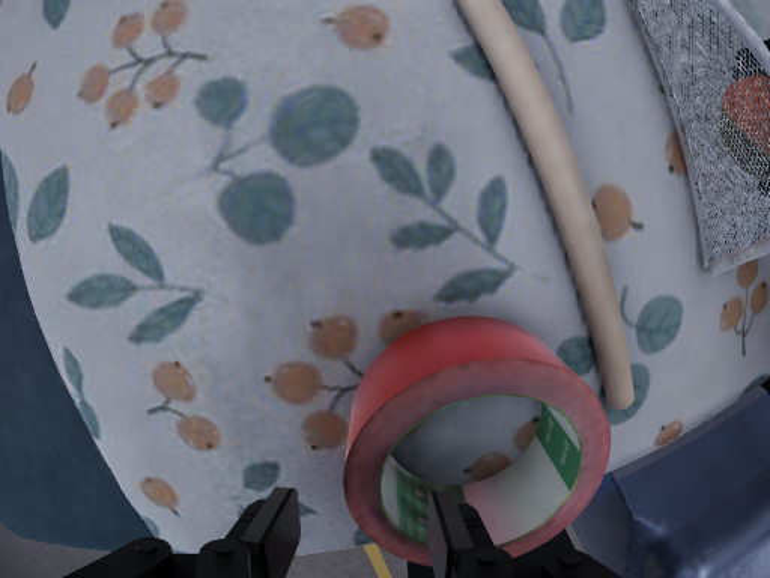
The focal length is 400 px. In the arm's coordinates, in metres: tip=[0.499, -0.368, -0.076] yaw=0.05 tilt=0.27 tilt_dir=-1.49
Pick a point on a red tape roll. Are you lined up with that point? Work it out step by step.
Red tape roll: at (462, 352)
Going straight down, the gripper lands at: (363, 491)
Gap right in the image ≈ 0.033 m
Gap up in the image ≈ 0.051 m
Image right, in the arm's axes = (cos(yaw), sin(yaw)) = (cos(0.05), sin(0.05)) = (0.999, 0.050)
Image up, in the arm's axes = (-sin(yaw), cos(yaw)) = (-0.050, 0.999)
Move = gap right * image right + gap up * image up = 0.033 * (0.999, 0.050) + 0.051 * (-0.050, 0.999) = (0.030, 0.053) m
Target = tip + move = (0.499, -0.368) + (0.030, 0.053) = (0.529, -0.315) m
Distance to move = sqrt(0.030^2 + 0.053^2) = 0.061 m
Lined up (within 0.02 m)? 0.061 >= 0.02, so no
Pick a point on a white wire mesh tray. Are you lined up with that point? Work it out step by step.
White wire mesh tray: at (700, 30)
Going straight down, the gripper lands at: (363, 491)
Gap right in the image ≈ 0.170 m
Gap up in the image ≈ 0.200 m
Image right, in the arm's axes = (cos(yaw), sin(yaw)) = (cos(0.05), sin(0.05)) = (0.999, 0.050)
Image up, in the arm's axes = (-sin(yaw), cos(yaw)) = (-0.050, 0.999)
Move = gap right * image right + gap up * image up = 0.170 * (0.999, 0.050) + 0.200 * (-0.050, 0.999) = (0.160, 0.208) m
Target = tip + move = (0.499, -0.368) + (0.160, 0.208) = (0.659, -0.160) m
Distance to move = sqrt(0.160^2 + 0.208^2) = 0.262 m
Lined up (within 0.02 m)? 0.262 >= 0.02, so no
